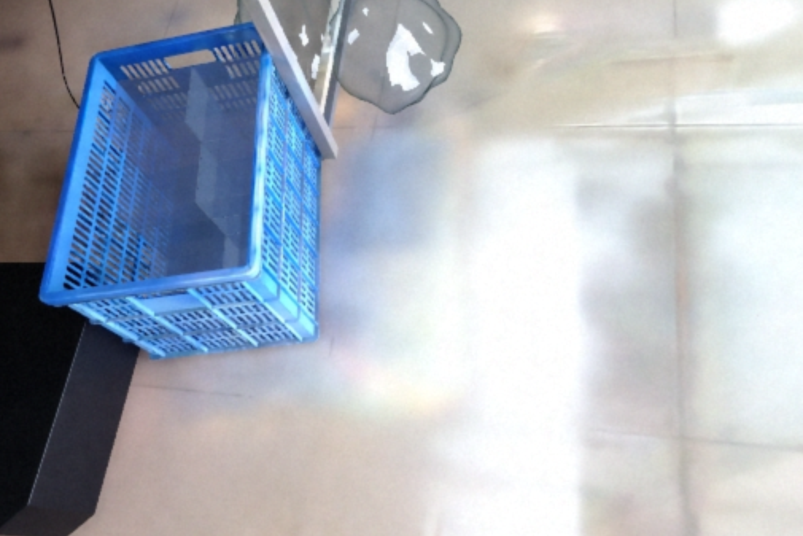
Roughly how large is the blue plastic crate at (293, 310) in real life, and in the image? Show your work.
Actual span ≈ 77.6 cm
Edge pixels: (179, 35), (179, 356)
Span in pixels = 356 - 35 = 321 px
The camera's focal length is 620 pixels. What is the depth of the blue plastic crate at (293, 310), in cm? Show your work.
Depth = focal length * actual span / span in pixels = 620 * 77.6 / 321 = 149.9 cm
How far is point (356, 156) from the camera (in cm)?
174.1
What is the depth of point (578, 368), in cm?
138.6
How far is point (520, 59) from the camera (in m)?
1.761
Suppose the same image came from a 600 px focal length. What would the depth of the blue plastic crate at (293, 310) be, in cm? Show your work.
Depth = focal length * actual span / span in pixels = 600 * 77.6 / 321 = 145.0 cm
